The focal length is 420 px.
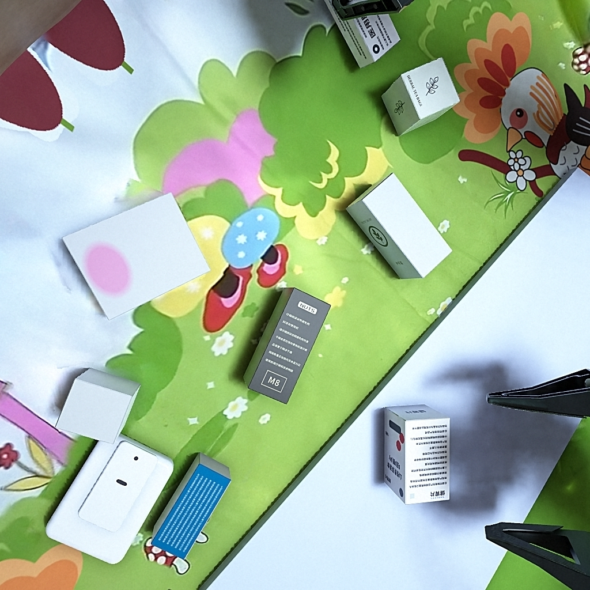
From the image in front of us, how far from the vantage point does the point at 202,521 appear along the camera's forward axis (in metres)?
0.323

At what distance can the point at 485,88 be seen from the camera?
39.9 cm

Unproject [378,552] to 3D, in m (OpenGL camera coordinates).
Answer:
(0.073, -0.226, -0.369)

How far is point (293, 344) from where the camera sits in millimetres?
322

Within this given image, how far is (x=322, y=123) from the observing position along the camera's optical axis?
36.9cm

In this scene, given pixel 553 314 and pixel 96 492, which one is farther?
pixel 553 314

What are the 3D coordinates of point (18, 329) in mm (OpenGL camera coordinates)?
(-210, -26, -319)

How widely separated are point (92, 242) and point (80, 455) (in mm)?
168

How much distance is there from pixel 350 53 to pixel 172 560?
45.7 centimetres

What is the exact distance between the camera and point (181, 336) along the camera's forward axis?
1.126 feet

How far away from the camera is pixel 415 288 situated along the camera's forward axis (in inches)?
15.20

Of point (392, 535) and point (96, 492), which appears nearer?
point (96, 492)

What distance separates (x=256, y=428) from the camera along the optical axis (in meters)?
0.356

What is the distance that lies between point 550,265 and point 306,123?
26.6 cm

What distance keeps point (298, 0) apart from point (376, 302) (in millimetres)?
257

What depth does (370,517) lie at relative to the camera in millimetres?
367
